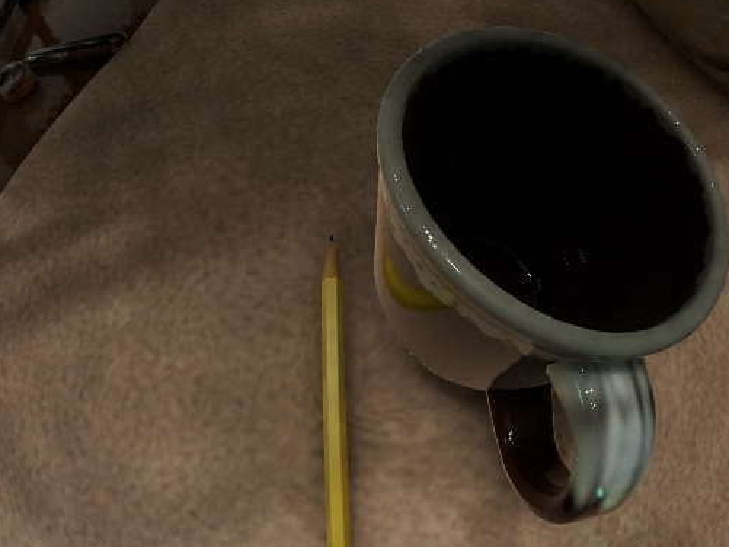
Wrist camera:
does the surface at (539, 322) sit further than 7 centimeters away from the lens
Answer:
no
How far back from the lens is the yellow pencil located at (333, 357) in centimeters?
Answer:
13.3 centimeters
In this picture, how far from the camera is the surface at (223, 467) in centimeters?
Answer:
12.4 centimeters
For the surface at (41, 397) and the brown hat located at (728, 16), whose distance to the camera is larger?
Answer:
the brown hat located at (728, 16)
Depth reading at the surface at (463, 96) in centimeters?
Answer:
9.7 centimeters
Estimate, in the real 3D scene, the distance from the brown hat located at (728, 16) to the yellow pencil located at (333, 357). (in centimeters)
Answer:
29.6 centimeters
